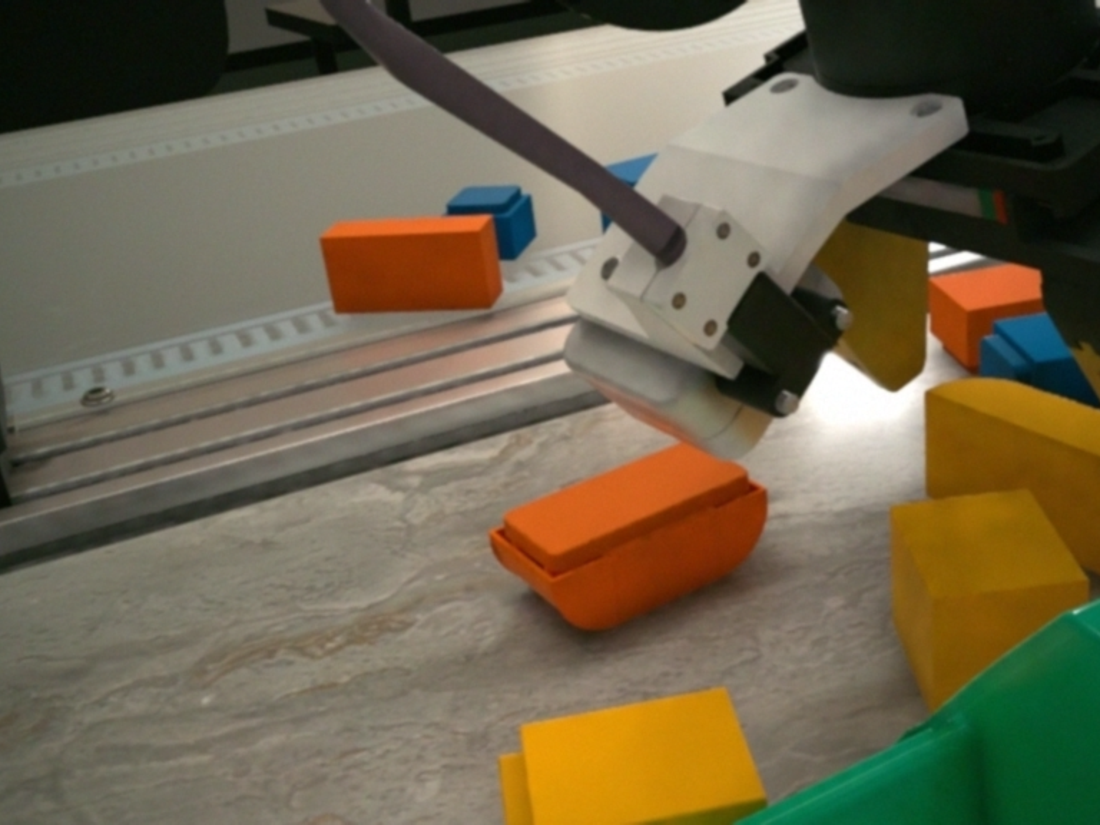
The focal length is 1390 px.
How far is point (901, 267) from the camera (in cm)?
35.8
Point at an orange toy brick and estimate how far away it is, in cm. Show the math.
Position in the image: (459, 272)
Opposite edges: (325, 269), (499, 261)
Apparent size = sqrt((499 - 325)^2 + (269 - 261)^2) = 174 px
Real size ≈ 6.7 cm
Depth = focal length * real size / apparent size = 1390 * 6.7 / 174 = 53.5 cm
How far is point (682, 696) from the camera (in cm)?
25.6
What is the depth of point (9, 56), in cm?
188.6
